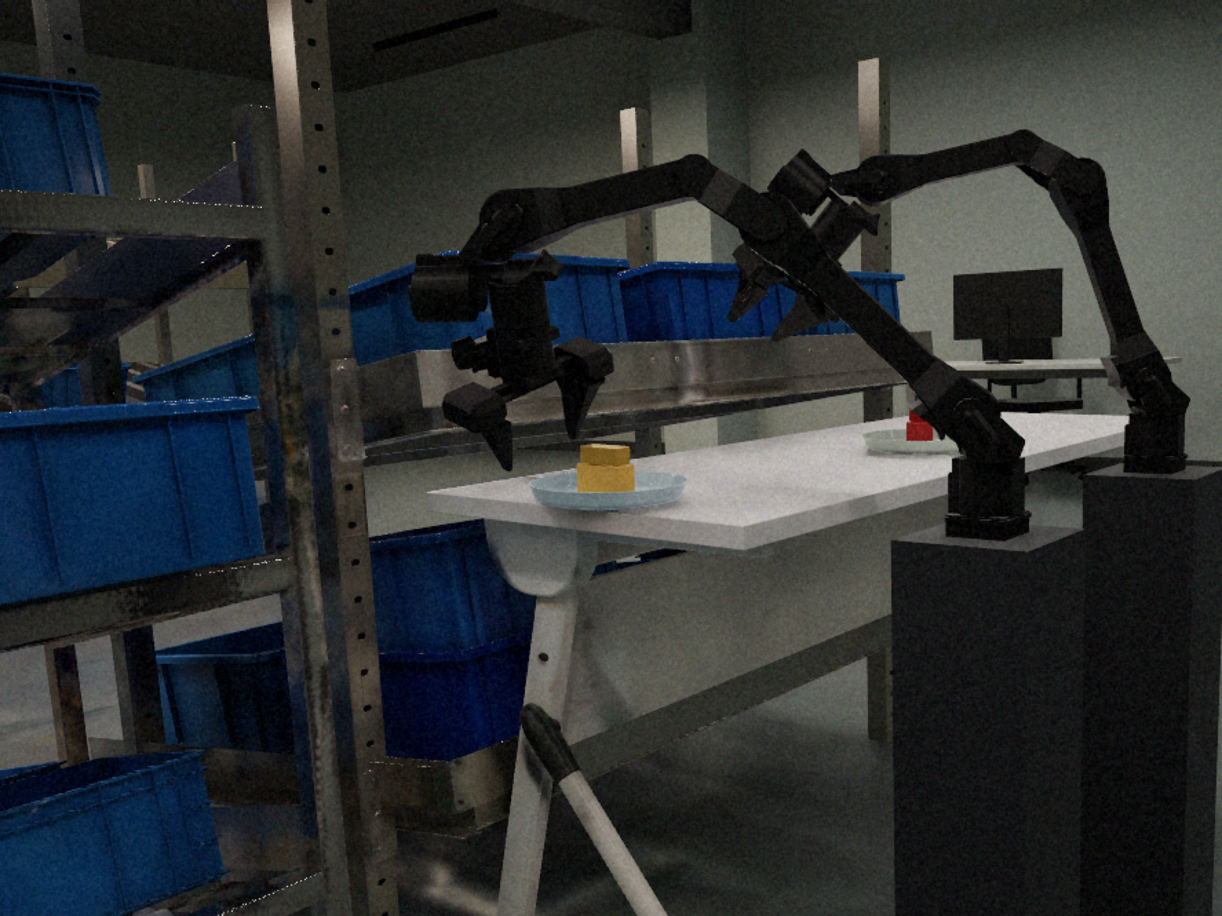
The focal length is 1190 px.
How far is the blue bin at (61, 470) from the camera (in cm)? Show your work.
Real size ≈ 17.4 cm
Opposite edges: (117, 403), (128, 581)
Size in the image = √((128 - 117)² + (581 - 403)²) = 178 px
Depth = focal length · real size / size in the image = 1190 · 17.4 / 178 = 116.3 cm
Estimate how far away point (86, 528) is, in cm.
114.9
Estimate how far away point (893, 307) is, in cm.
247.1
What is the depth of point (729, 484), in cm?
150.2
